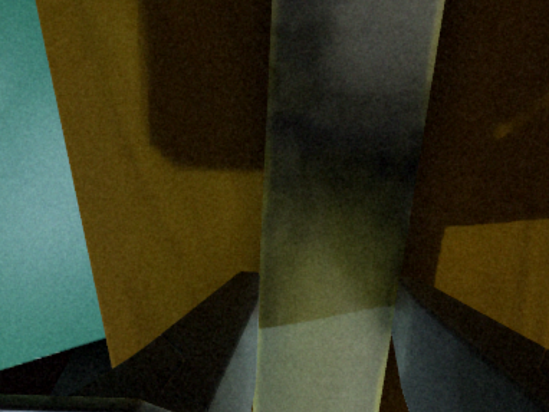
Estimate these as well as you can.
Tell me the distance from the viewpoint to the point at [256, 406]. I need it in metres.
0.116 meters.
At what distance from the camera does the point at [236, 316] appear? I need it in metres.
0.082 meters.
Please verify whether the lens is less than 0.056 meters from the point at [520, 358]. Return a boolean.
False
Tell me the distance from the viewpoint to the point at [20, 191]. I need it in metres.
0.440 meters.
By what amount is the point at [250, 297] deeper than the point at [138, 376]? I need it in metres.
0.028 meters.
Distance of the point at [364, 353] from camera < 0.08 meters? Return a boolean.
False
